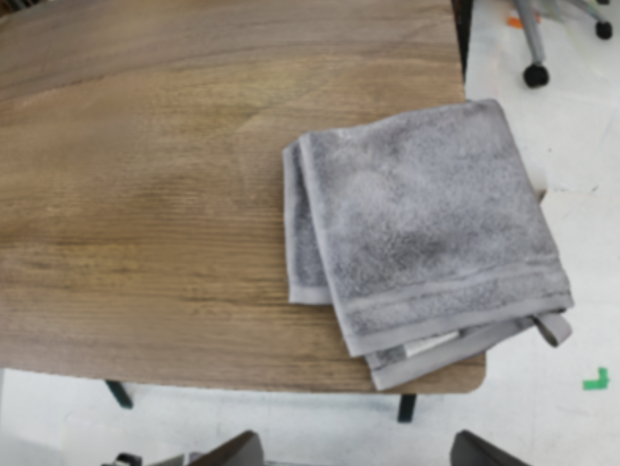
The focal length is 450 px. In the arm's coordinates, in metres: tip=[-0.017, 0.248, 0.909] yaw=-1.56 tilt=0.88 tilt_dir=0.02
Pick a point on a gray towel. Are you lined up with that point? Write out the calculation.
Gray towel: at (417, 261)
Going straight down, the gripper lands at: (358, 397)
Gap right in the image ≈ 0.039 m
Gap up in the image ≈ 0.098 m
Image right, in the arm's axes = (cos(yaw), sin(yaw)) = (cos(-1.56), sin(-1.56)) = (0.011, -1.000)
Image up, in the arm's axes = (-sin(yaw), cos(yaw)) = (1.000, 0.011)
Move = gap right * image right + gap up * image up = 0.039 * (0.011, -1.000) + 0.098 * (1.000, 0.011) = (0.098, -0.038) m
Target = tip + move = (-0.017, 0.248) + (0.098, -0.038) = (0.081, 0.210) m
Length of the move = sqrt(0.098^2 + (-0.038)^2) = 0.105 m
Lined up (within 0.02 m)? 0.105 >= 0.02, so no
